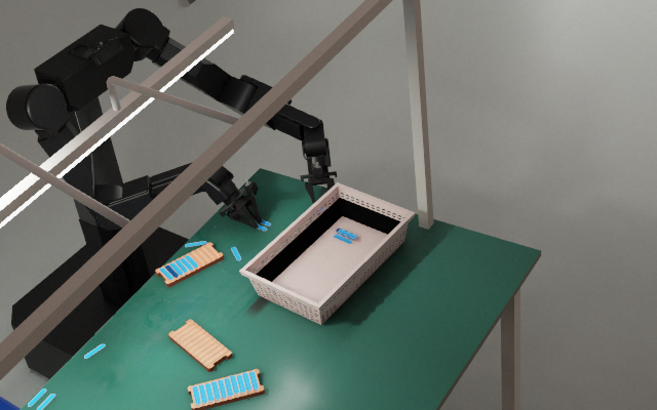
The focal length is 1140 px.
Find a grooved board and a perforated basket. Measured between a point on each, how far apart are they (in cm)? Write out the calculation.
Grooved board: pixel (202, 258), depth ≈ 309.8 cm
Perforated basket: pixel (288, 277), depth ≈ 301.8 cm
Difference across the image ≈ 24.2 cm
Depth difference = 309.8 - 301.8 = 8.0 cm
Straight-line distance = √(difference across the image² + depth difference²) = √(24.2² + 8.0²) = 25.5 cm
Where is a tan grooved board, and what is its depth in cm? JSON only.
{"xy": [201, 346], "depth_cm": 283.8}
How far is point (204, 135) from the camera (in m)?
4.826
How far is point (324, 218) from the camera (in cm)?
313.3
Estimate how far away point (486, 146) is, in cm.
456.3
